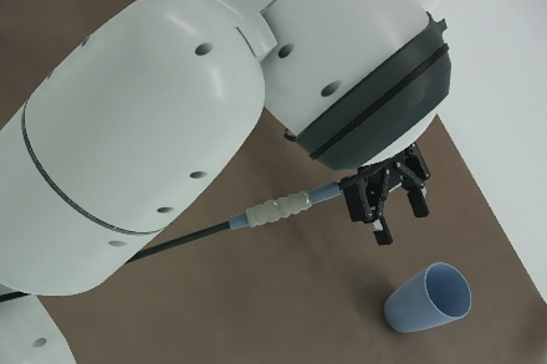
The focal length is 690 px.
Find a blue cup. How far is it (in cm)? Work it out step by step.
Pixel: (424, 293)
Opposite edges: (384, 312), (467, 284)
Span in pixels = sqrt((467 - 384)**2 + (312 - 284)**2) = 88 px
Actual span ~ 12.0 cm
Depth = focal length * actual span / span in pixels = 690 * 12.0 / 88 = 94.1 cm
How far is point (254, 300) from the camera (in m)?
0.907
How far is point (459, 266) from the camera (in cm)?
110.4
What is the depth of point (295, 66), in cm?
38.4
